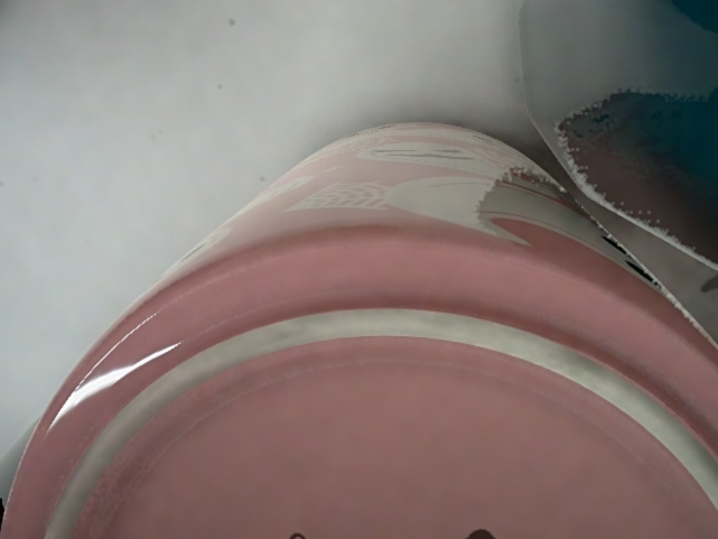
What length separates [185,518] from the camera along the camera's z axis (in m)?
0.080

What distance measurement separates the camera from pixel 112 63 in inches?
7.21

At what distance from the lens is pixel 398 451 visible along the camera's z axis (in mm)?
77

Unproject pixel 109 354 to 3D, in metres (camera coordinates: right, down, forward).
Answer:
(-0.023, 0.008, 0.077)

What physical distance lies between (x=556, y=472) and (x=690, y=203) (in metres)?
0.041

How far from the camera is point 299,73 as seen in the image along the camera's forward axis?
0.181 metres

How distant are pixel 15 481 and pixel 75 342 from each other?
126 millimetres

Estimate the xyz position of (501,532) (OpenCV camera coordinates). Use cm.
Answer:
(1.4, 2.5, 7.8)

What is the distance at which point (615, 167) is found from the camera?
121mm

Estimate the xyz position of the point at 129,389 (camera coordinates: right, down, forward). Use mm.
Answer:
(-21, 11, 77)

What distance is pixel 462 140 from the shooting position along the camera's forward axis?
0.478ft

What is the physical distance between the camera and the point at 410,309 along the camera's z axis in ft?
0.230

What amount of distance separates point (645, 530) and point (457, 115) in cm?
12.1

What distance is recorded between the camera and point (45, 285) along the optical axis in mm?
199

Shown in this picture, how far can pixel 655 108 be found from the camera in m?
0.093
